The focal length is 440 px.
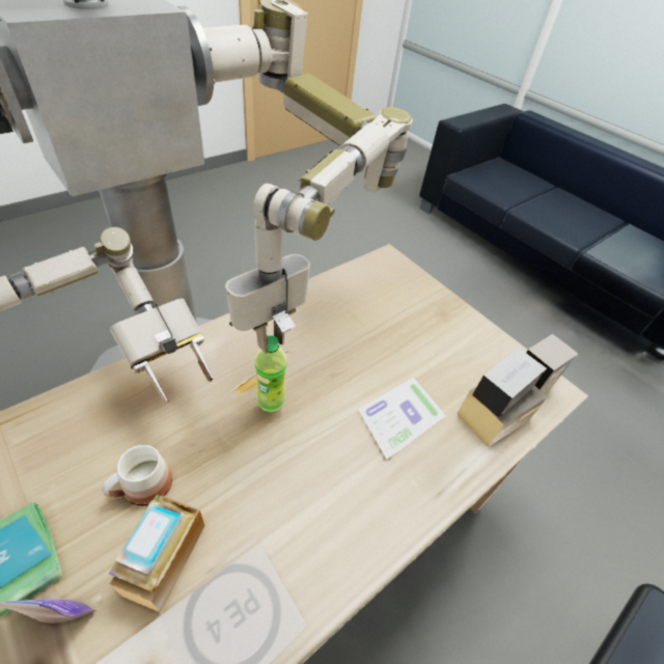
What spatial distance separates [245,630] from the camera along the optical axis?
0.727m

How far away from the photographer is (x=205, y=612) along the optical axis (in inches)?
29.06

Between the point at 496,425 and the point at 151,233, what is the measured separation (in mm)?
866

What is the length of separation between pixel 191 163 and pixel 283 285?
392 mm

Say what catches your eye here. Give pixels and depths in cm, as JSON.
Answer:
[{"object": "small blue packet", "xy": [150, 526], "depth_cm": 69.5}, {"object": "box", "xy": [496, 398], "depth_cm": 92.8}, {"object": "white printed sheet", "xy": [397, 414], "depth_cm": 104.3}, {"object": "purple bag", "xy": [38, 608], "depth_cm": 59.1}]

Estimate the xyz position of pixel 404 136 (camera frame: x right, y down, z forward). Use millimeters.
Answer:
(140, -378, 852)

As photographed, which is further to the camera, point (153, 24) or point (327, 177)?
point (153, 24)

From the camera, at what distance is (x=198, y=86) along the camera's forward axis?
867 mm

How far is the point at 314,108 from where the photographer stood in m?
0.928

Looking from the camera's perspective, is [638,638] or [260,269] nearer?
[260,269]

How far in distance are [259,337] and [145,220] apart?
38.6 cm

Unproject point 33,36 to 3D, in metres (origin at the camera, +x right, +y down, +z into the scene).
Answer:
(-0.434, -0.429, 0.641)

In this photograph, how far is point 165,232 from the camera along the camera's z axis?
3.286 ft

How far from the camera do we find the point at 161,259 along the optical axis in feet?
3.390

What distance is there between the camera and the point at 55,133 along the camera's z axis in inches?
28.82

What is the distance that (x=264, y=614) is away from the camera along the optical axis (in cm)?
74.4

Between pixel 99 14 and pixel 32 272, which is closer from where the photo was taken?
pixel 99 14

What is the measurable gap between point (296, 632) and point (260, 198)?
2.279 ft
